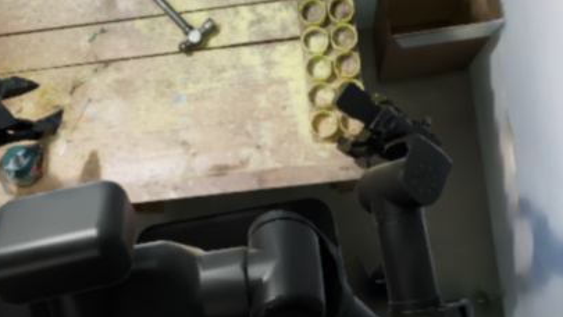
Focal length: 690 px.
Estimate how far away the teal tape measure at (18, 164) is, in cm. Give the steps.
Real size ≈ 7.6 cm
Opposite edges: (8, 148), (29, 179)
Apparent size = √((29 − 8)² + (179 − 148)²) = 37 px
Distance = focal length × real size ÷ apparent size = 690 × 7.6 ÷ 37 = 141.7 cm
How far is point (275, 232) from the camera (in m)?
0.816
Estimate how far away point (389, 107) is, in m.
1.176
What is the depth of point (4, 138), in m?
1.152
